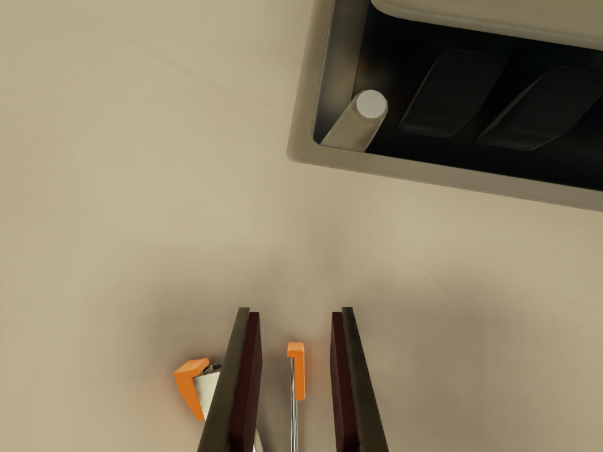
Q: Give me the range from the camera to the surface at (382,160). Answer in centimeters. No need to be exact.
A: 18 cm.
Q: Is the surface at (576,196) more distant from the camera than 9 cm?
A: Yes.
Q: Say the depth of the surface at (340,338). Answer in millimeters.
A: 116 mm.
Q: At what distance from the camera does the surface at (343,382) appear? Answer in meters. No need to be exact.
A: 0.10 m.
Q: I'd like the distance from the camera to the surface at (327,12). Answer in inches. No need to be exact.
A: 7 in.
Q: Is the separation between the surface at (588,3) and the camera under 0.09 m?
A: No.
